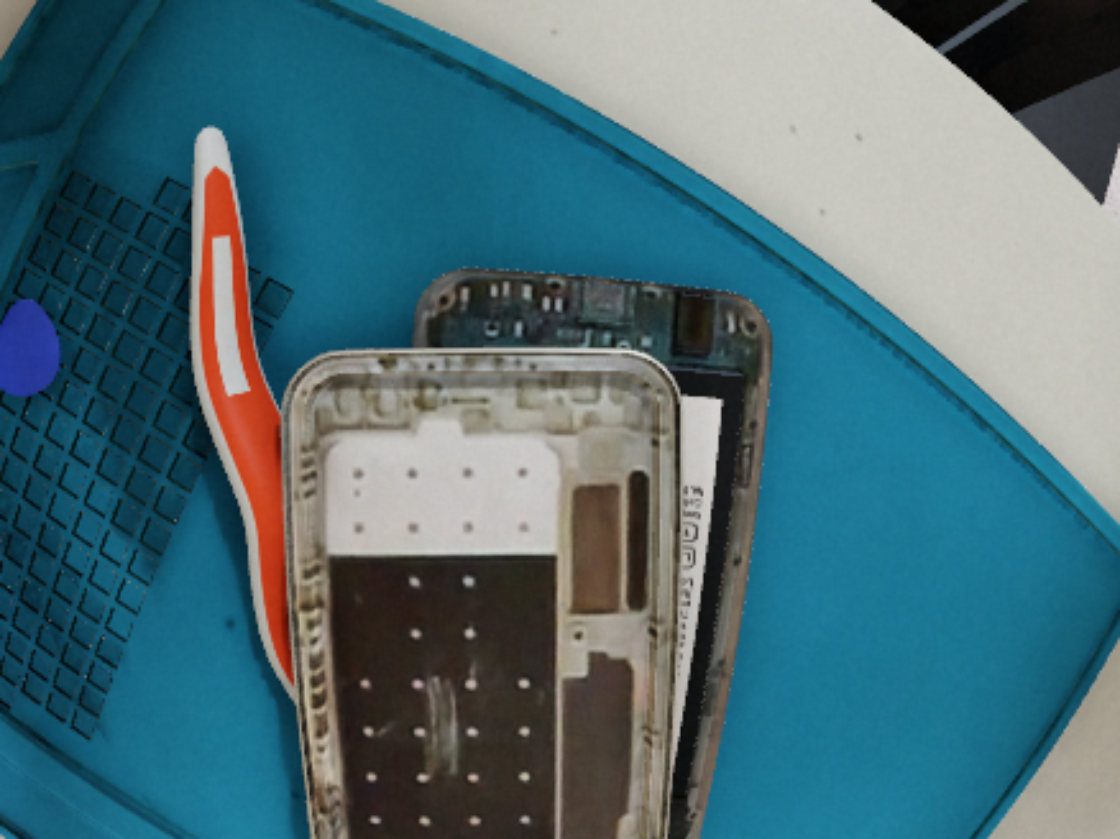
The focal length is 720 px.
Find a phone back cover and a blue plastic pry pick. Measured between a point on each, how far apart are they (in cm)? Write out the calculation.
Phone back cover: pixel (441, 694), depth: about 13.0 cm
Blue plastic pry pick: pixel (14, 364), depth: about 12.8 cm
Offset in the image plane: about 11.6 cm
Depth offset = 13.0 - 12.8 = 0.2 cm
Distance = sqrt(offset in the image plane^2 + depth offset^2) = sqrt(11.6^2 + 0.2^2) = 11.6 cm
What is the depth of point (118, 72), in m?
0.121
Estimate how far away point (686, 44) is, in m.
0.126
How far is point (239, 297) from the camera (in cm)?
12.2
